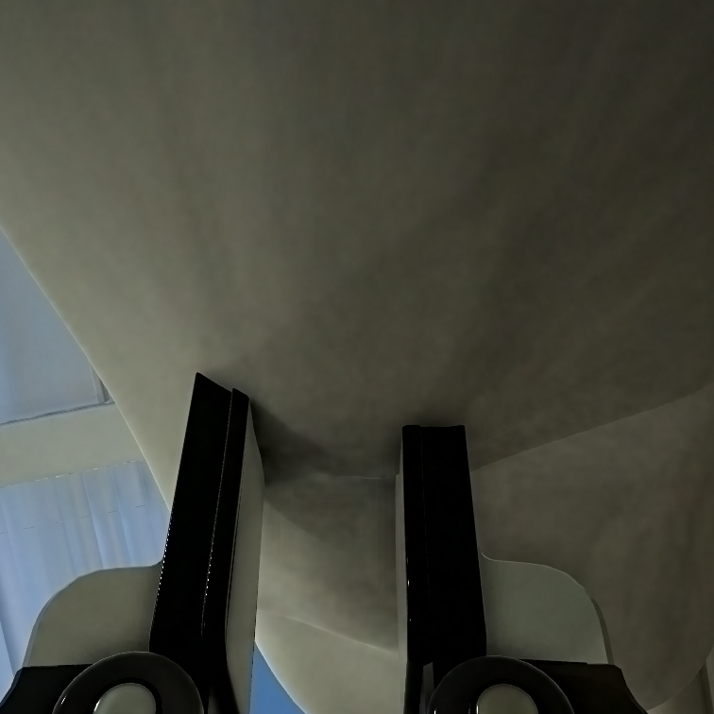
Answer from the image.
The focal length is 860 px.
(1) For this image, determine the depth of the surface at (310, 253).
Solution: 8.3 cm
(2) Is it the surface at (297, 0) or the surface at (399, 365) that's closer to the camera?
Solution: The surface at (297, 0)
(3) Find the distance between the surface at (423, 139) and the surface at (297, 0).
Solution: 1.5 cm
